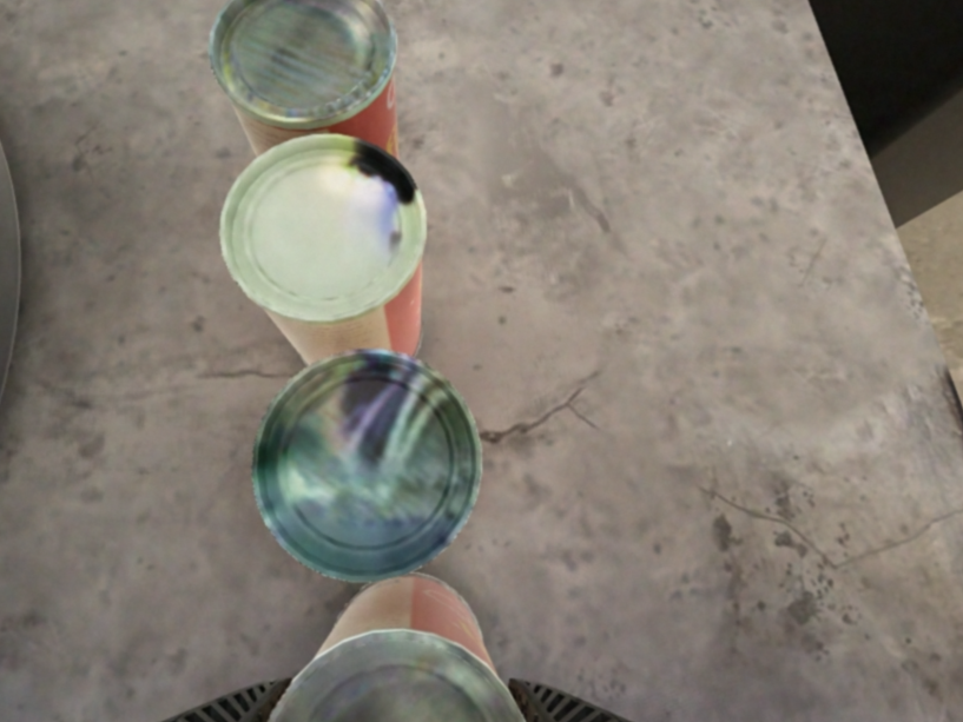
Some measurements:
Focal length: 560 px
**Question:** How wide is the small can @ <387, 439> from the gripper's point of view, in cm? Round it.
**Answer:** 5 centimeters

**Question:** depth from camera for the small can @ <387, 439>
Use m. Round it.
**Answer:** 0.13 meters

